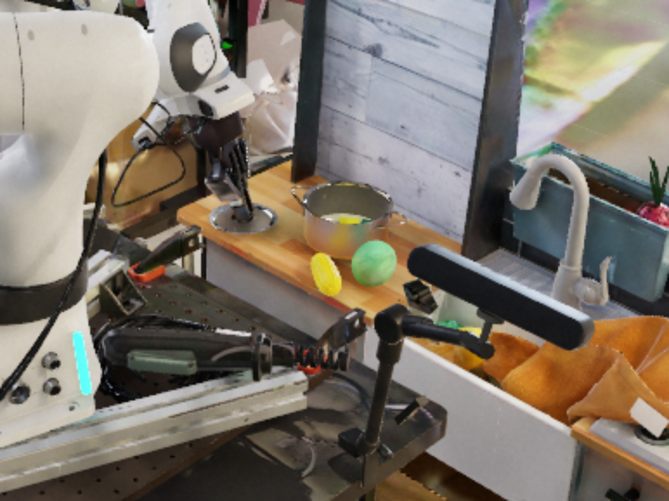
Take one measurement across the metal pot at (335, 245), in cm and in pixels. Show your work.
Physical span ≈ 13.5 cm
Edges: (305, 224), (398, 212)
Span in the image = √((398 − 305)² + (224 − 212)²) = 94 px
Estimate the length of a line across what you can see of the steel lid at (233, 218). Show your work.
Physical span ≈ 9.8 cm
Edges: (209, 218), (277, 218)
Span in the image = 277 − 209 = 68 px
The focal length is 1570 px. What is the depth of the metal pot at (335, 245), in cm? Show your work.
Depth = focal length × physical span / span in the image = 1570 × 13.5 / 94 = 225.5 cm
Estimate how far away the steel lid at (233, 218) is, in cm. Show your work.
Depth = focal length × physical span / span in the image = 1570 × 9.8 / 68 = 226.3 cm
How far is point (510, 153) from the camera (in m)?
2.213
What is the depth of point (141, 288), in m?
1.862
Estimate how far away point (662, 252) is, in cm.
204.3
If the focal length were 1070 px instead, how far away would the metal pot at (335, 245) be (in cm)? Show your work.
Depth = focal length × physical span / span in the image = 1070 × 13.5 / 94 = 153.7 cm
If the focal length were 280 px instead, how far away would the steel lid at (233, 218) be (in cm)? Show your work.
Depth = focal length × physical span / span in the image = 280 × 9.8 / 68 = 40.4 cm
